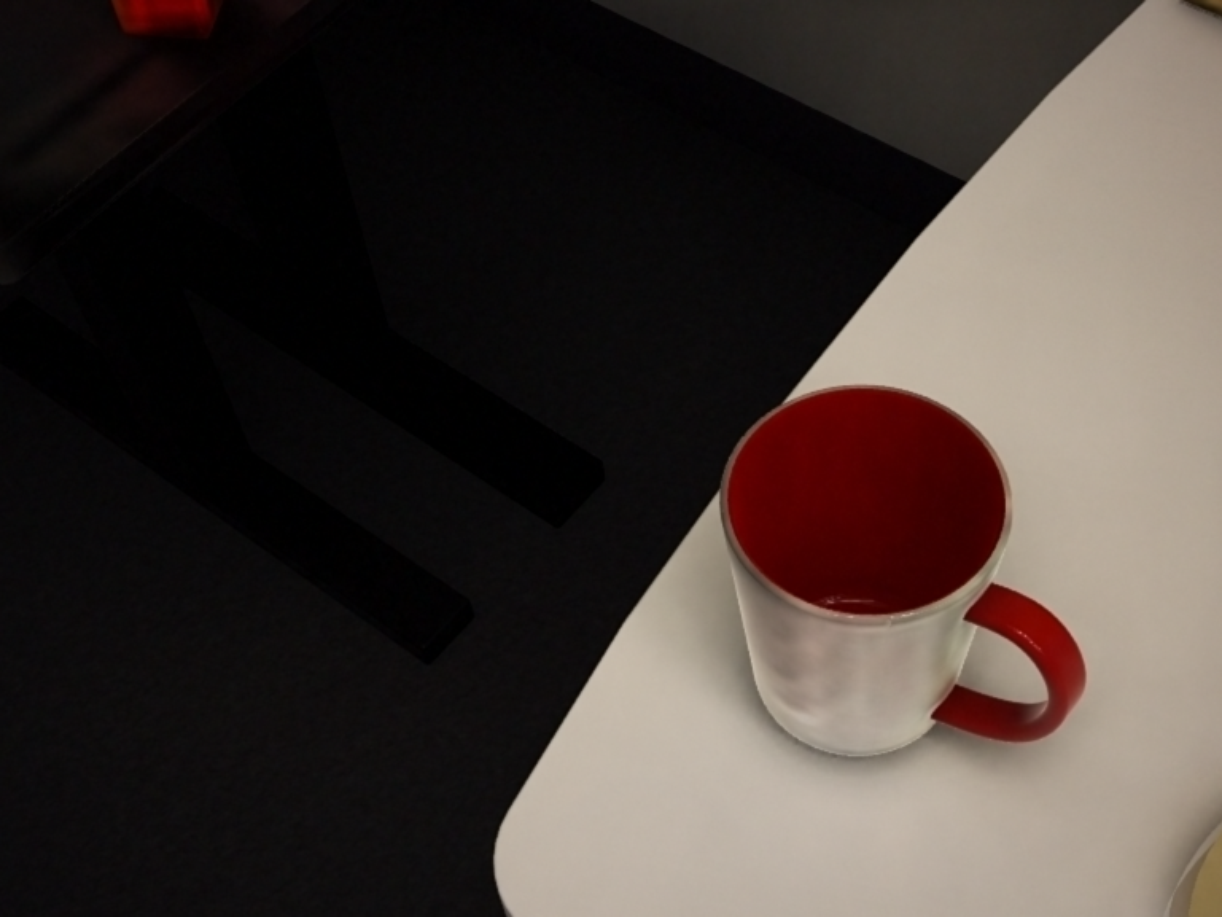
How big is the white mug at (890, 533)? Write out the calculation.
Actual size: about 12.2 cm
Opposite edges: (859, 385), (931, 727)
Apparent size = sqrt((931 - 859)^2 + (727 - 385)^2) = 349 px
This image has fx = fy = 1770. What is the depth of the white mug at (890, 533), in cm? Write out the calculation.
Distance from the camera = focal length * actual size / apparent size = 1770 * 12.2 / 349 = 61.9 cm
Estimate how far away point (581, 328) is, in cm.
168.0
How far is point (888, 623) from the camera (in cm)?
51.9
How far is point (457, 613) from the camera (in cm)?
146.0
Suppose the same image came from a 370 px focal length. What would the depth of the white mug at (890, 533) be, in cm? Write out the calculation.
Distance from the camera = focal length * actual size / apparent size = 370 * 12.2 / 349 = 12.9 cm
